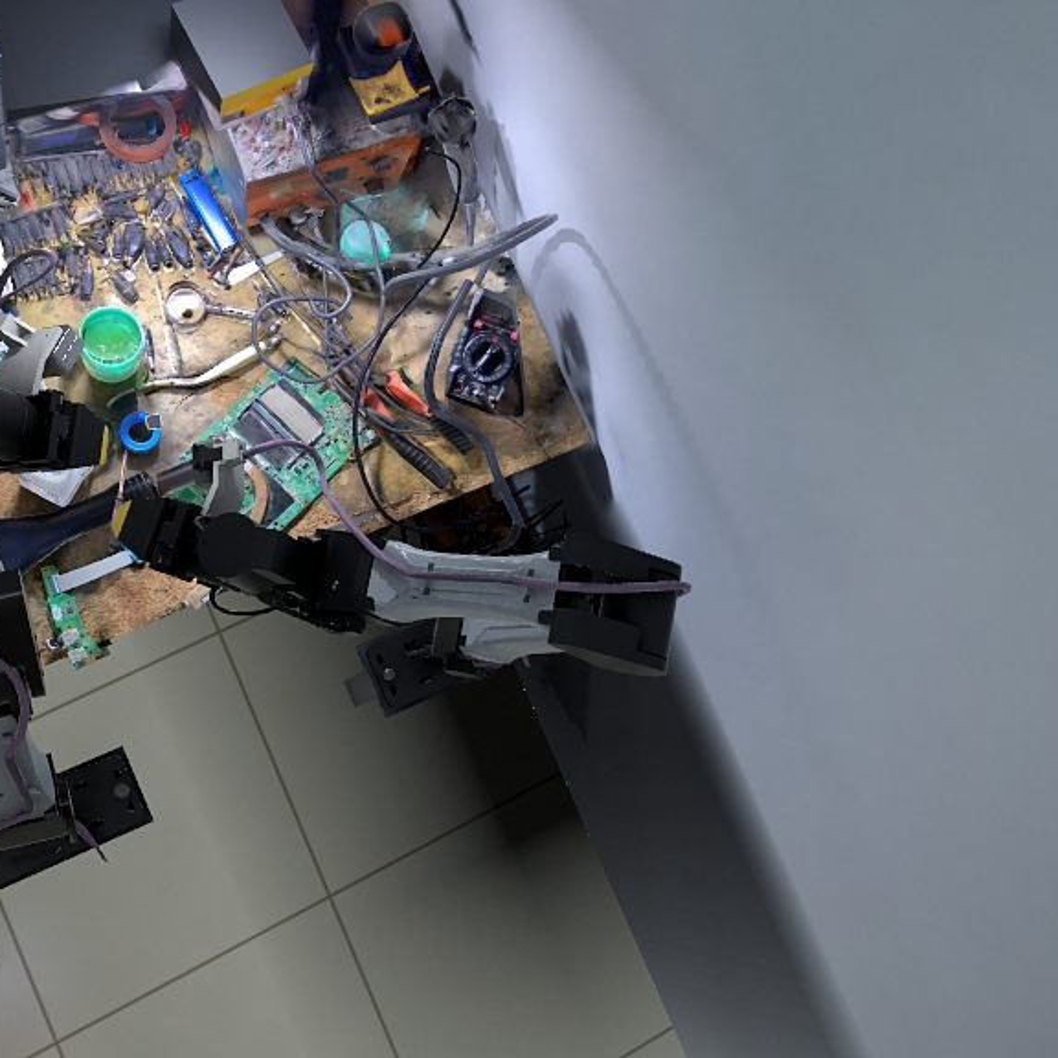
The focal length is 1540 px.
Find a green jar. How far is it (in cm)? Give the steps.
Pixel: (100, 335)
Opposite edges: (111, 307), (111, 381)
Span in the image = 381 - 307 = 74 px
Physical span ~ 7.6 cm
Distance from the camera = focal length * physical span / span in the image = 1540 * 7.6 / 74 = 158.2 cm
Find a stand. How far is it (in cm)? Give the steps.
Pixel: (397, 92)
Opposite edges: (362, 9), (406, 115)
Span in the image = sqrt((406 - 362)**2 + (115 - 9)**2) = 115 px
Physical span ~ 10.9 cm
Distance from the camera = focal length * physical span / span in the image = 1540 * 10.9 / 115 = 146.0 cm
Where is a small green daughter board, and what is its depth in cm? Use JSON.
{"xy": [56, 588], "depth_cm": 151.0}
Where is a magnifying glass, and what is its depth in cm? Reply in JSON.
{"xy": [188, 313], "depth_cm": 159.0}
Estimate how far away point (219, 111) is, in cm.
144.3
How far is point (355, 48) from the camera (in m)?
1.513
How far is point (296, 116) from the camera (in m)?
1.486
